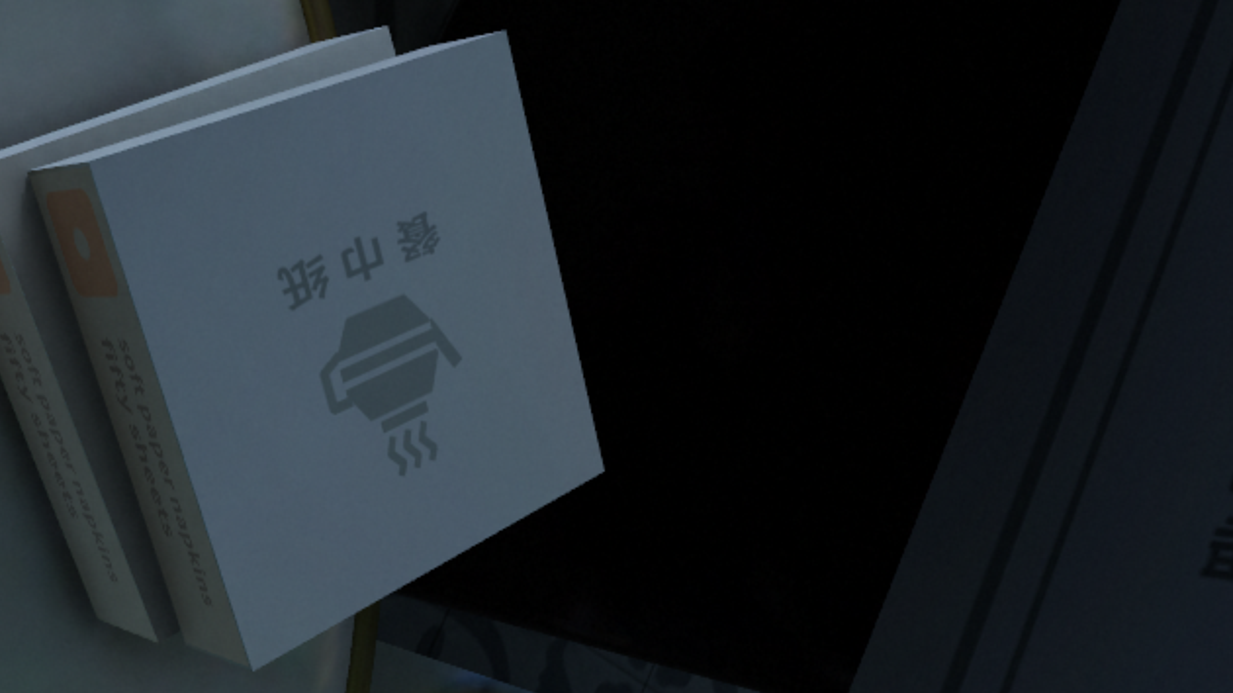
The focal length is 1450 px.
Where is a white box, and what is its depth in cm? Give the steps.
Position in the image: (333, 447)
Endpoints: (265, 98), (415, 579)
Apparent size = √((415 − 265)² + (579 − 98)²) = 504 px
True size ≈ 11.9 cm
Distance from the camera = focal length × true size / apparent size = 1450 × 11.9 / 504 = 34.2 cm
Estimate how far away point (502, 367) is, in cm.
36.7
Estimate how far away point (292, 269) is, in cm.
32.6
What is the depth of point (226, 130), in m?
0.312
